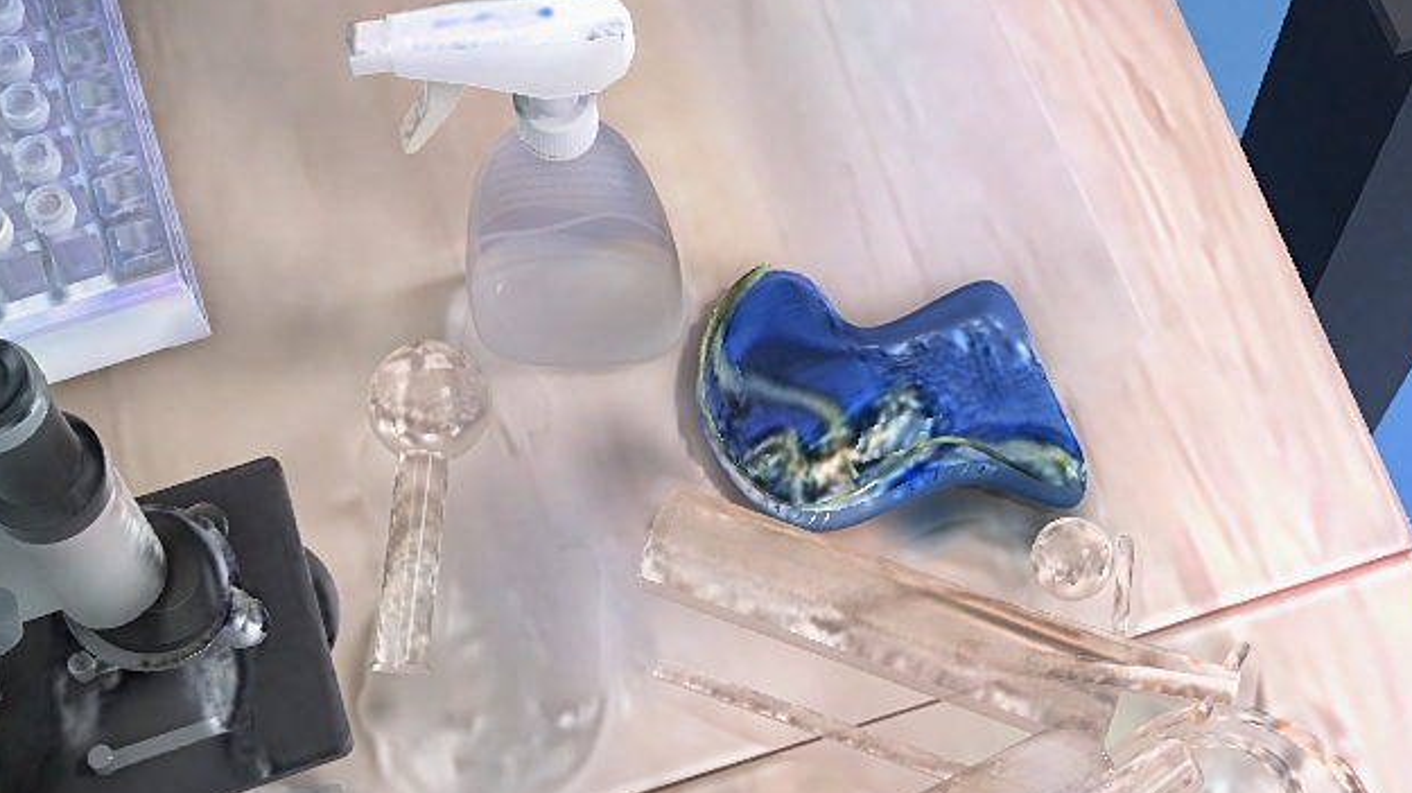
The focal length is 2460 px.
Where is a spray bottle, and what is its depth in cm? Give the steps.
Pixel: (541, 290)
Edges: (465, 250), (673, 239)
Span in pixels = sqrt((673 - 465)**2 + (250 - 239)**2) = 208 px
Actual span ~ 7.7 cm
Distance from the camera = focal length * actual span / span in pixels = 2460 * 7.7 / 208 = 91.1 cm
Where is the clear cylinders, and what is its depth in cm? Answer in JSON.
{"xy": [1056, 654], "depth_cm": 89.5}
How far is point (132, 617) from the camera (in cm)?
76.2
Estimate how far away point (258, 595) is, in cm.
83.5
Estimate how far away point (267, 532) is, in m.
0.846
